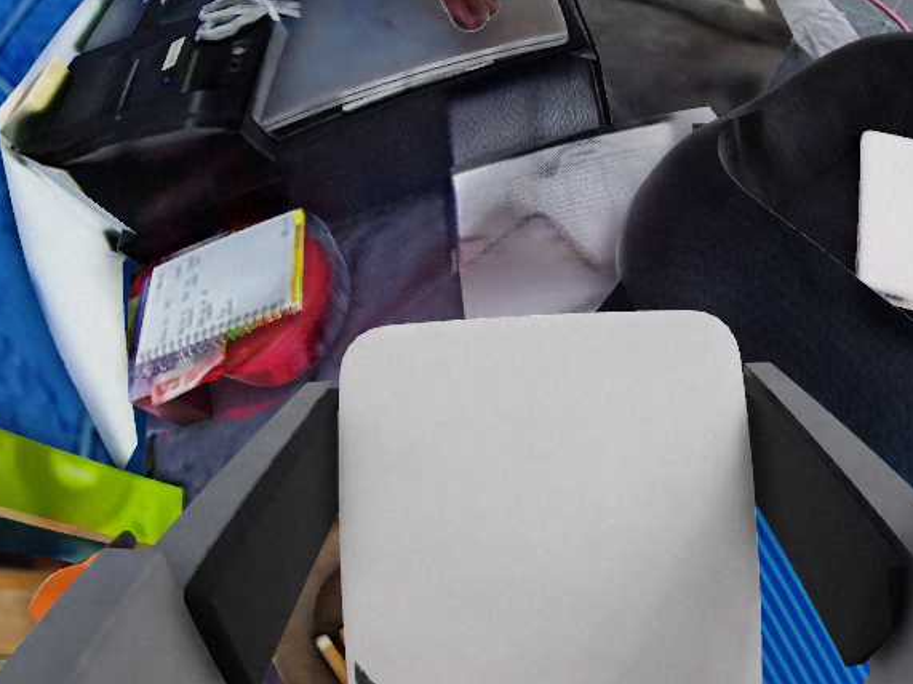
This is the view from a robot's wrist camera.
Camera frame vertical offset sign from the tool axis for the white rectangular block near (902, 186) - up
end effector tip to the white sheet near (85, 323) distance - 41.2 cm
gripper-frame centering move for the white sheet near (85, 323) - 31.9 cm left; 4.2 cm down
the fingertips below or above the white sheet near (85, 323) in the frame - below
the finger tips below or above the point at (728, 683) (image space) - above
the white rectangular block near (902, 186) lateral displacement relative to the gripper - 22.0 cm right
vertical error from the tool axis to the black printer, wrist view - 9.5 cm up
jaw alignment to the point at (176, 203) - 25.0 cm left; 2.9 cm up
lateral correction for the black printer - left
